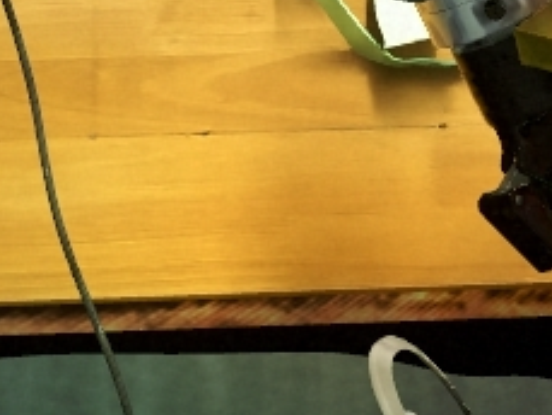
Estimate how far from the lens the point at x=208, y=338 is.
4.13 m
Compared with the point at x=382, y=85, is the point at x=160, y=384 farther from the camera? Write 1 for yes and 0 for no.
1
how much deeper in the frame is the point at x=514, y=396 than the point at x=261, y=208
1.11 m
How far from the camera would you say the point at x=220, y=206 is?
2.99 m
